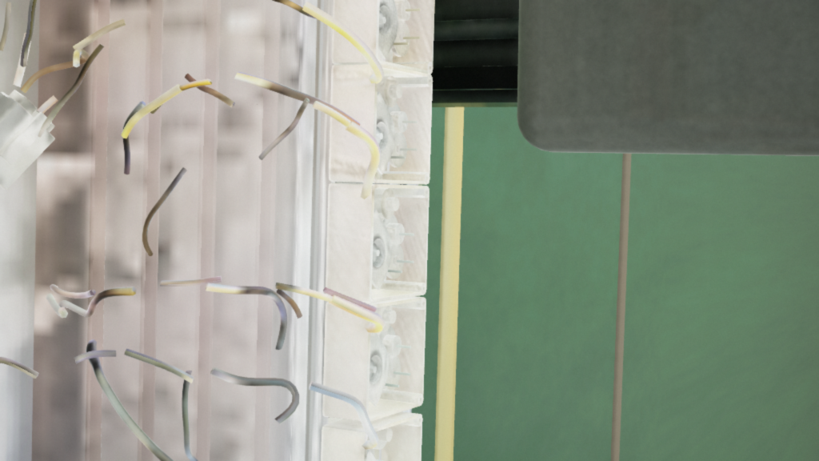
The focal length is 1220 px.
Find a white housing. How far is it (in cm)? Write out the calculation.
Position in the image: (393, 226)
Edge pixels: (375, 301), (378, 184)
Span in the image = √((378 − 375)² + (301 − 184)²) = 117 px
Real span ≈ 5.0 cm
Depth = focal length × real span / span in the image = 1220 × 5.0 / 117 = 52.1 cm
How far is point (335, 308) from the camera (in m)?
0.52
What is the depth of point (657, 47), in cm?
67.6
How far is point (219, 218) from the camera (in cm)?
51.2
